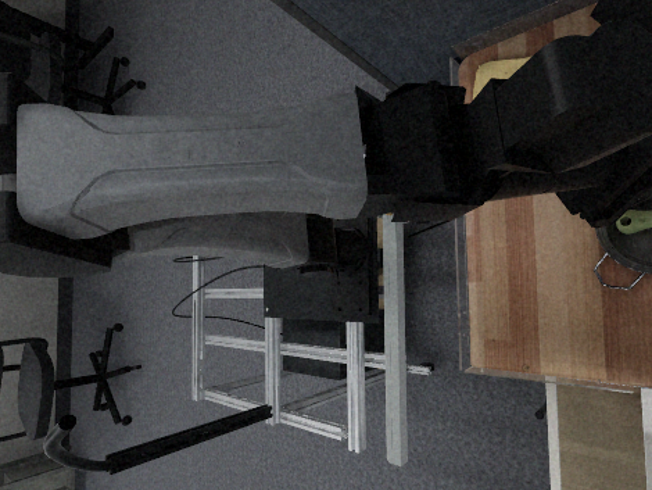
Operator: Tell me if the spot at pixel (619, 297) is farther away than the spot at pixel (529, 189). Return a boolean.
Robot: true
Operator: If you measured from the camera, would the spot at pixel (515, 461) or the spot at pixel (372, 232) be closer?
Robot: spot at pixel (372, 232)
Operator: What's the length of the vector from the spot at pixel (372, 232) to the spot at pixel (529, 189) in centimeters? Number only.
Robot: 31.5
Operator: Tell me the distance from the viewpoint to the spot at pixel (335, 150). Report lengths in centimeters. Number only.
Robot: 21.4
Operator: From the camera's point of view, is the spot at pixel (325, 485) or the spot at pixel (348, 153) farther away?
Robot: spot at pixel (325, 485)
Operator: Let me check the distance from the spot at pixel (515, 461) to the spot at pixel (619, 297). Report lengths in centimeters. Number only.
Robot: 79.1
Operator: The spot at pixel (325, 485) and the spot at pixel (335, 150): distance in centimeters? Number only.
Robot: 145.0
